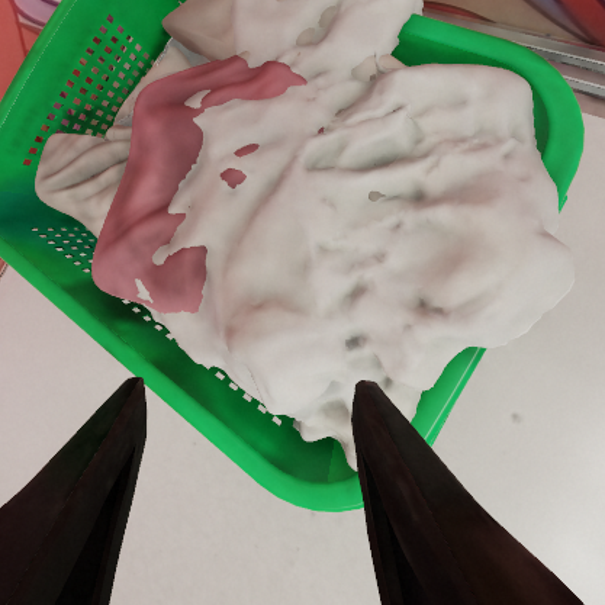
The range from the camera to the surface at (195, 285) is 20.6 cm.
The Euclidean distance from the surface at (360, 3) to the surface at (266, 64) measures 6.1 cm.
Relative to the camera, the surface at (266, 64) sits at a depth of 19.2 cm.
The camera is separated from the surface at (360, 3) by 18.3 cm.
The vector from the surface at (557, 525) to the surface at (186, 430) has a length of 25.2 cm.
The z-distance from the camera to the surface at (557, 525) is 30.1 cm.
From the lens, the surface at (317, 266) is about 18.2 cm away.
By my estimate, the surface at (186, 430) is 34.7 cm from the camera.
